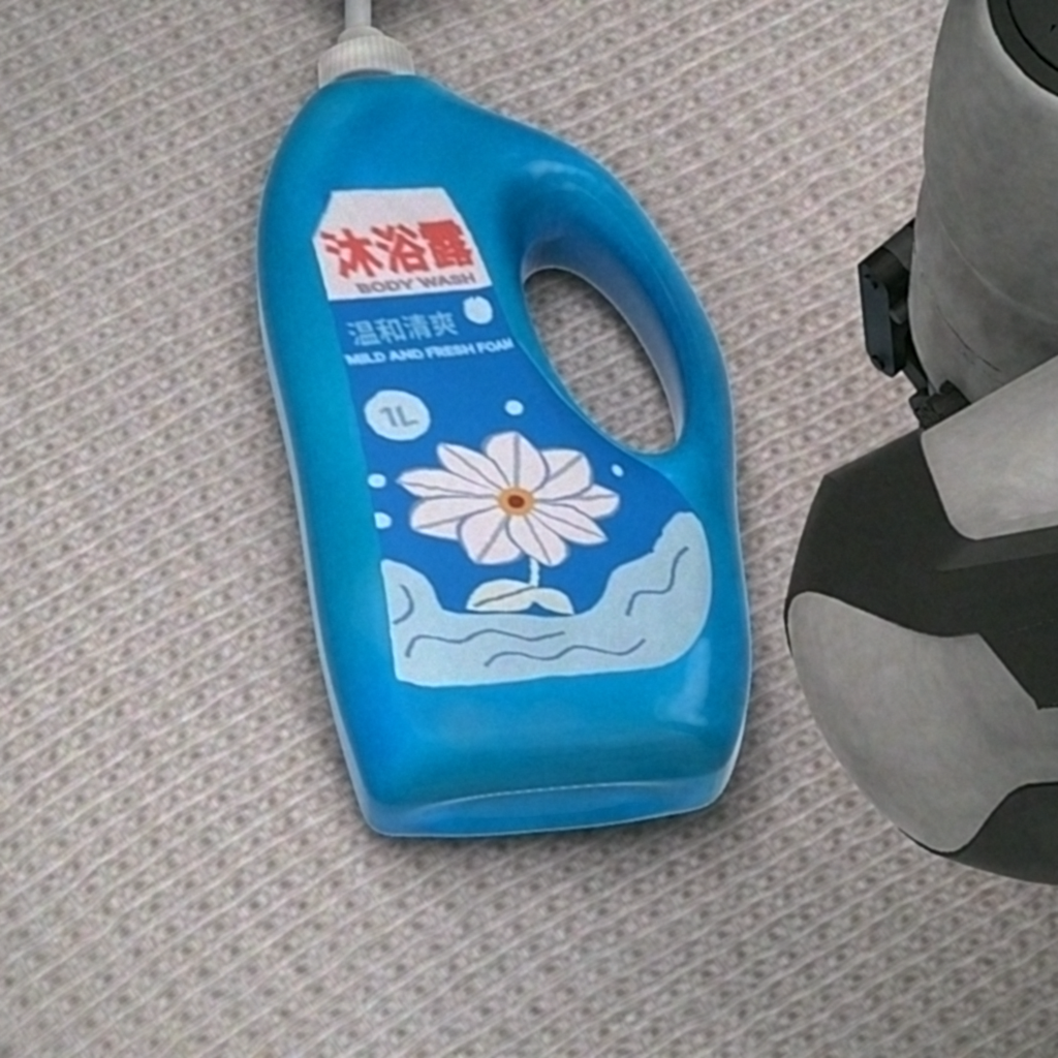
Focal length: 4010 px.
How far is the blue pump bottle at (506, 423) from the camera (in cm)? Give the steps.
Real span ≈ 23.4 cm
Edges: (446, 88), (580, 827)
Span in pixels = √((580 − 446)² + (827 − 88)²) = 751 px
Distance from the camera = focal length × real span ÷ span in pixels = 4010 × 23.4 ÷ 751 = 124.9 cm
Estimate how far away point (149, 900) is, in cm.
117.3
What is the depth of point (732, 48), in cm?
130.2
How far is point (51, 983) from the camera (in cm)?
116.1
